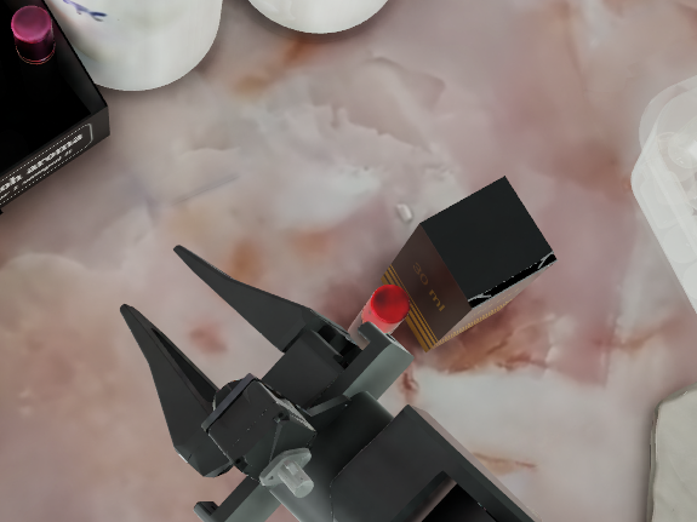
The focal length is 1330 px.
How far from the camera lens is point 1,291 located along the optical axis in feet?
2.205

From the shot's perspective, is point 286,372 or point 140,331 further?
point 140,331

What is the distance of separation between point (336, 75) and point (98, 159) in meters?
0.138

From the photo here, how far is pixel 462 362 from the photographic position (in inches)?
27.50

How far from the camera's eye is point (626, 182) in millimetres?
739

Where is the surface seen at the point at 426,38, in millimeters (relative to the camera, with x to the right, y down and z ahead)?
(43, -124, 744)

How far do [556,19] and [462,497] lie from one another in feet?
1.135

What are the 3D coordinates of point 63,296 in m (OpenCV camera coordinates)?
(-0.146, 0.018, 0.676)

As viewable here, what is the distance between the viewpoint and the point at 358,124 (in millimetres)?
725

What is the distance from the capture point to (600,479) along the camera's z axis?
693 millimetres

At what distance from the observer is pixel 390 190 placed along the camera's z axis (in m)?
0.718

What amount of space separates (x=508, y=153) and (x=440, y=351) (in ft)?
0.391

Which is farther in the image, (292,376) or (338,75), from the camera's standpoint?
(338,75)

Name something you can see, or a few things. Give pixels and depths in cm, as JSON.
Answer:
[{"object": "pink-capped vial", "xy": [41, 66], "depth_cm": 65.3}]

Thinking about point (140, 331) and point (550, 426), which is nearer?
point (140, 331)

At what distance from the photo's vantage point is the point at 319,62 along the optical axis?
0.731 metres

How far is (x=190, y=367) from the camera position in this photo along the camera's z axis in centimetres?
56.9

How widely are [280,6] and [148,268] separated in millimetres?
156
